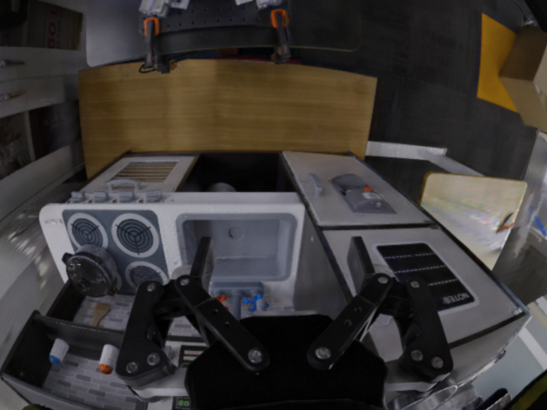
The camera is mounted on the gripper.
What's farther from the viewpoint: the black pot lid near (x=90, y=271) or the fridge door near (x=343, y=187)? The fridge door
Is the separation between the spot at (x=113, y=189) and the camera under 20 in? No
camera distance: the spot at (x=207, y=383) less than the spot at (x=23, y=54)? Yes
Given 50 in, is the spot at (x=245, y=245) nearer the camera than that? Yes
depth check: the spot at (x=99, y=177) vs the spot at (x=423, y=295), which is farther The spot at (x=99, y=177)
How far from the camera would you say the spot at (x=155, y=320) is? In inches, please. 5.0 in
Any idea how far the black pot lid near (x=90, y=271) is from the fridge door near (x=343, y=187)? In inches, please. 25.9 in
